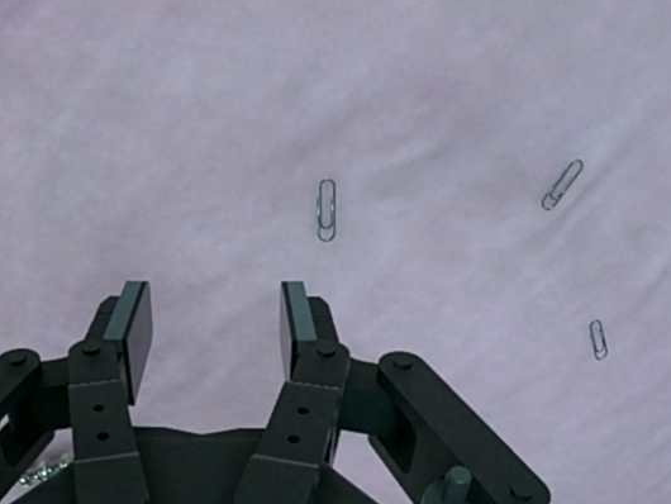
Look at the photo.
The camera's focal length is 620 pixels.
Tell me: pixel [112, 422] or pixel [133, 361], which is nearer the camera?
pixel [112, 422]
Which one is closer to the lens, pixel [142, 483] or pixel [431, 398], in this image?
pixel [142, 483]
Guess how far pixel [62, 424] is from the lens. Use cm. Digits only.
14.0
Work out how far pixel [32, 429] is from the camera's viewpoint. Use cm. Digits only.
13.6
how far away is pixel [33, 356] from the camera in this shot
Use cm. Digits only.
13.6
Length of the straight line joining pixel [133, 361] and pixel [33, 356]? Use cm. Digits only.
2.9
